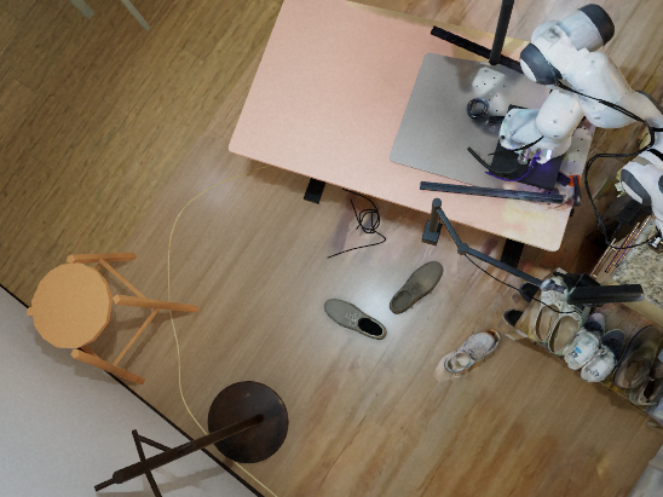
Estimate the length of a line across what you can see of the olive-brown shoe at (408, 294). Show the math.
True size ≈ 31.0 cm
Edges: (391, 311), (440, 263)
Apparent size = sqrt((440 - 391)^2 + (311 - 263)^2) = 69 px
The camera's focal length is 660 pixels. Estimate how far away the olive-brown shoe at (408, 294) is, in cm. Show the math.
Depth = focal length * true size / apparent size = 660 * 31.0 / 69 = 296.5 cm
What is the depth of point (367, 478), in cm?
287.2
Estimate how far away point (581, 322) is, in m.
2.333
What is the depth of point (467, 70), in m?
2.303
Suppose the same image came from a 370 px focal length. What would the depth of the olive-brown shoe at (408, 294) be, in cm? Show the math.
Depth = focal length * true size / apparent size = 370 * 31.0 / 69 = 166.2 cm
